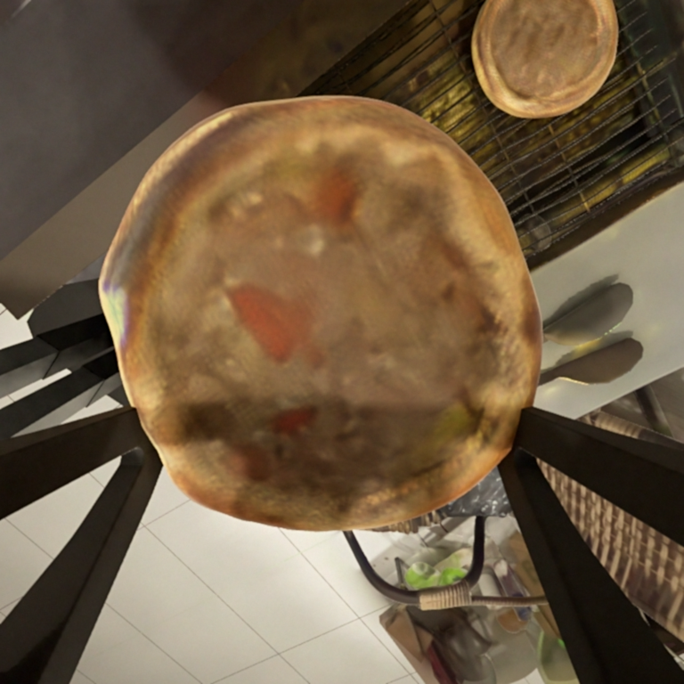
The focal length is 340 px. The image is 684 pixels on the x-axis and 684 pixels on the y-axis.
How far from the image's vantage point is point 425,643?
142.0 cm

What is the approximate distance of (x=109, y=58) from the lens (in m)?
0.166

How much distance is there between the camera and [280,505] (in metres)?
0.090

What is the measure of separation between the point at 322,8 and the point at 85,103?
15.4 cm

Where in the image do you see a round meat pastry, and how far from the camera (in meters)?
[362, 298], 0.078 meters

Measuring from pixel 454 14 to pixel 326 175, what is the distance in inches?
13.93

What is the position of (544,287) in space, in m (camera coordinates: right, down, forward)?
(0.194, -0.052, 0.326)

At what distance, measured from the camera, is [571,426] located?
0.066 metres

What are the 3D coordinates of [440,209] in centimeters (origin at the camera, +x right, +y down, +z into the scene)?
(2.1, -2.8, 7.1)

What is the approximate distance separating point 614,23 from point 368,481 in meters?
0.383

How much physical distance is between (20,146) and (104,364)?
24.41 inches

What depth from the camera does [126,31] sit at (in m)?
0.159

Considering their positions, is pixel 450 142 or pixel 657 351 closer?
pixel 450 142

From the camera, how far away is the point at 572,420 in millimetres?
70

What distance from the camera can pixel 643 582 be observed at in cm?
68.3

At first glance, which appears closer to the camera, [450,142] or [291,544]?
[450,142]

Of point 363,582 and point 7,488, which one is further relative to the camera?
point 363,582

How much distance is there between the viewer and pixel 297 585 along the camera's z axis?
5.366 ft
